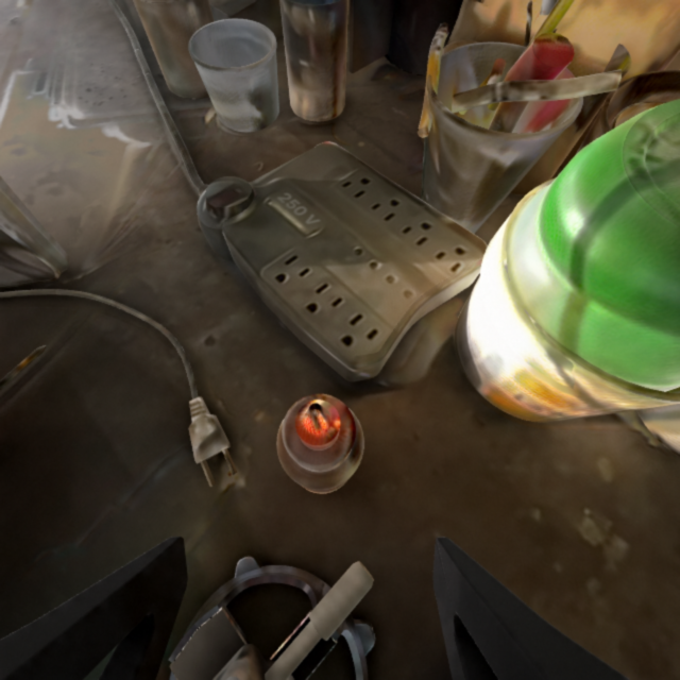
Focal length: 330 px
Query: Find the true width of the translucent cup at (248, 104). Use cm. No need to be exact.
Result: 6 centimetres
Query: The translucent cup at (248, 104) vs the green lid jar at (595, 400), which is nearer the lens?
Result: the green lid jar
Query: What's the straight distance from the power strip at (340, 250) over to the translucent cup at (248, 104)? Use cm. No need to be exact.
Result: 17 centimetres
